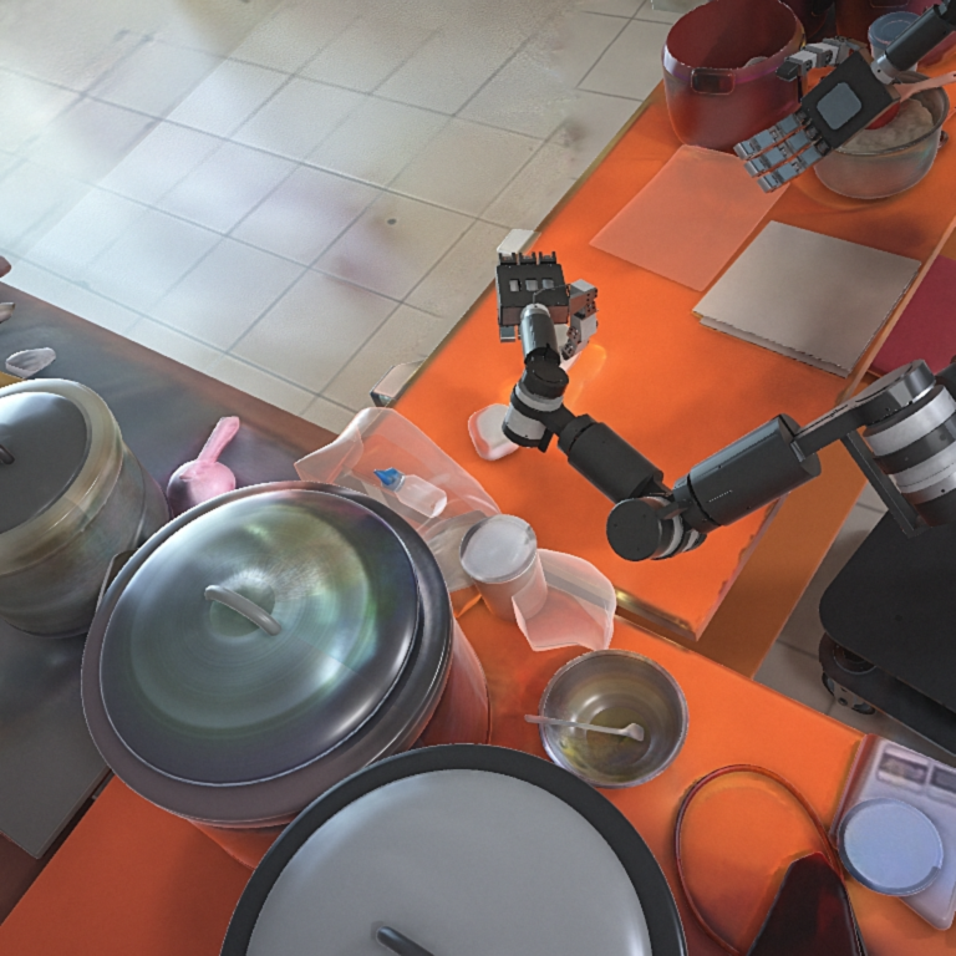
- What's the actual width across the steel pot lid at pixel x=264, y=656, in m?
- about 0.41 meters
- The large steel pot at pixel x=249, y=825 from the steel pot lid at pixel x=264, y=656, distance, in m?
- about 0.19 meters
- Range to the large steel pot at pixel x=249, y=825, in m?
- about 1.30 meters
